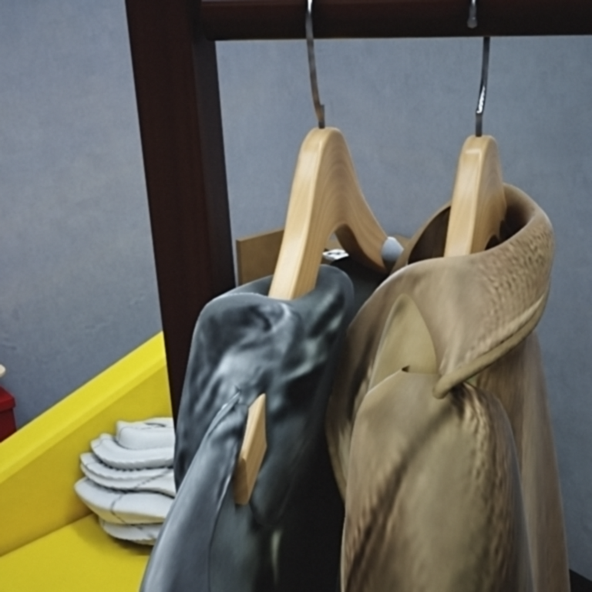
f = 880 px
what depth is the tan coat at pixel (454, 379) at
348 mm
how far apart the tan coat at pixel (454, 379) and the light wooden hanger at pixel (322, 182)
138 mm
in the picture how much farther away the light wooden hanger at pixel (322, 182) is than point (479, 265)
66 mm
